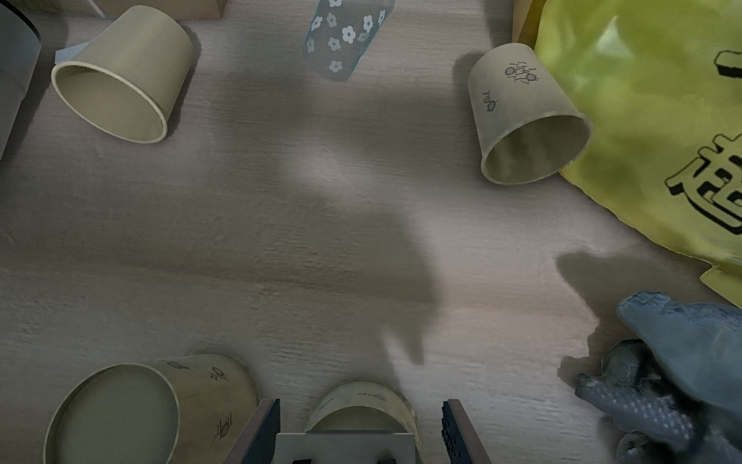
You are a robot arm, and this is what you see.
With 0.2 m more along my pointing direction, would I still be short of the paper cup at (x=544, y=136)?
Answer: No
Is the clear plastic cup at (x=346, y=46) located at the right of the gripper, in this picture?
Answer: No
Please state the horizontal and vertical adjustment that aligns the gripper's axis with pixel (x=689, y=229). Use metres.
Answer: Right by 0.212 m, up by 0.090 m
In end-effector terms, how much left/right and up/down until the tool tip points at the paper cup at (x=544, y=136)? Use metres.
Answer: Right by 0.139 m, up by 0.159 m
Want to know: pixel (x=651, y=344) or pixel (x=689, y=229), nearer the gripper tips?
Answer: Pixel (x=651, y=344)
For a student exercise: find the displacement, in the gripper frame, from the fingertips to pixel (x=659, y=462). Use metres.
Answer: Right by 0.158 m, down by 0.032 m, forward by 0.013 m
